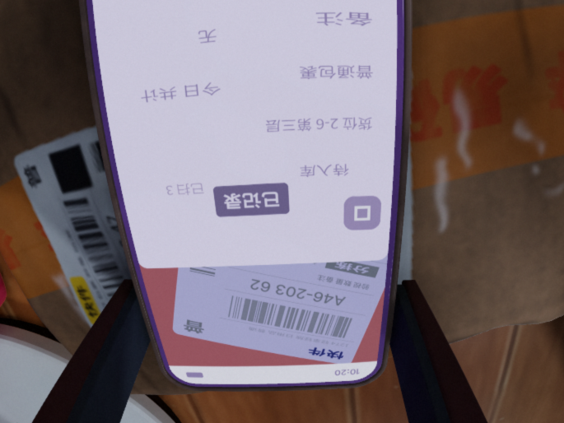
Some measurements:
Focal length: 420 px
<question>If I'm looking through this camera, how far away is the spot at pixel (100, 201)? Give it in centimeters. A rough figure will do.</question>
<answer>I'd estimate 13 centimeters.</answer>
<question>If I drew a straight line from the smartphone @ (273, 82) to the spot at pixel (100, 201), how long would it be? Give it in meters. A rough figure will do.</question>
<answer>Best guess: 0.07 meters.</answer>
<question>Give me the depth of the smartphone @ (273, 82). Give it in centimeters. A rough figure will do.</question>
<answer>9 centimeters.</answer>
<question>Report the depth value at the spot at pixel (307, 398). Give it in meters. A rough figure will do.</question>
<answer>0.35 meters from the camera.</answer>
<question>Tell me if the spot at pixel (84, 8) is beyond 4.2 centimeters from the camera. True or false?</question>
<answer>True</answer>
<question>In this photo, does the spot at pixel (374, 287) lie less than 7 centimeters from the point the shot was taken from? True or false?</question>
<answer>False</answer>
